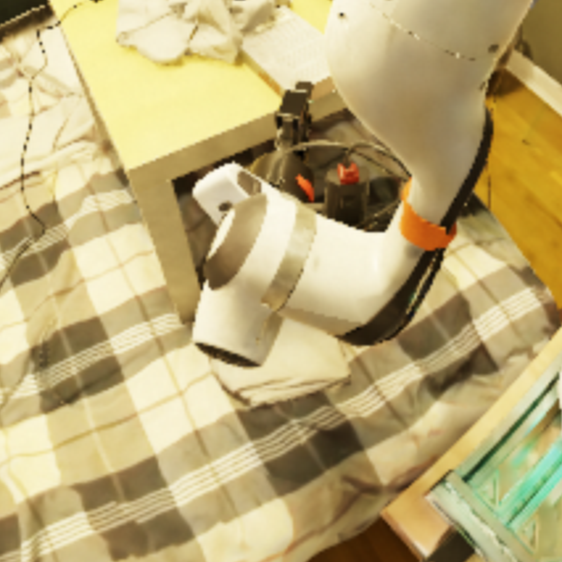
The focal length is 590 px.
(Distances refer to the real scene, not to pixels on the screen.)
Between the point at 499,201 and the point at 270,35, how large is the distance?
144.5 centimetres

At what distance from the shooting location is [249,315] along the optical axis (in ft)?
1.677

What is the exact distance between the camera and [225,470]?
905mm

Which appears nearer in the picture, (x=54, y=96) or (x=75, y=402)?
(x=75, y=402)

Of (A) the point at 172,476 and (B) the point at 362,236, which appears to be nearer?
(B) the point at 362,236

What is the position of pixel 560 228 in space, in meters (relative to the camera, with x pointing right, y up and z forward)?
(0.983, 0.140, 1.918)

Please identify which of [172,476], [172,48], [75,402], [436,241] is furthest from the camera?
[75,402]

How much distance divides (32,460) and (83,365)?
0.197 meters

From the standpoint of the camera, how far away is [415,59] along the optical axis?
11.90 inches

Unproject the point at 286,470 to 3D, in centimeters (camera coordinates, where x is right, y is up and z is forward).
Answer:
(1.8, -29.6, 89.8)

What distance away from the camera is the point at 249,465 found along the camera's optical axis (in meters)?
0.911

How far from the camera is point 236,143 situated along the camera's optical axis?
0.748 m

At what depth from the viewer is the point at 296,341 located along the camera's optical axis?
39.49 inches

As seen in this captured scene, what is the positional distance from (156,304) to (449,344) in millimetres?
532

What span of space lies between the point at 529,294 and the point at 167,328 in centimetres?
66.4

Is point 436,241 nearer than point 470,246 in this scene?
Yes

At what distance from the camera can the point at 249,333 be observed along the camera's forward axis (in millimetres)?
524

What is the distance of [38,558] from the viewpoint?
2.674 ft

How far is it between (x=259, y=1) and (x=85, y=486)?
30.94 inches

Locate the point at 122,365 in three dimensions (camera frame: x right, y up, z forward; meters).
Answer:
(-0.272, -0.153, 1.011)

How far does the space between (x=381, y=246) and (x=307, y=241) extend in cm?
6.6

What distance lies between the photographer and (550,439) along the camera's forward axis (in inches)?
28.44

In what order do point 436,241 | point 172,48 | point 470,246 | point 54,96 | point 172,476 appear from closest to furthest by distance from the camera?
1. point 436,241
2. point 172,48
3. point 172,476
4. point 470,246
5. point 54,96
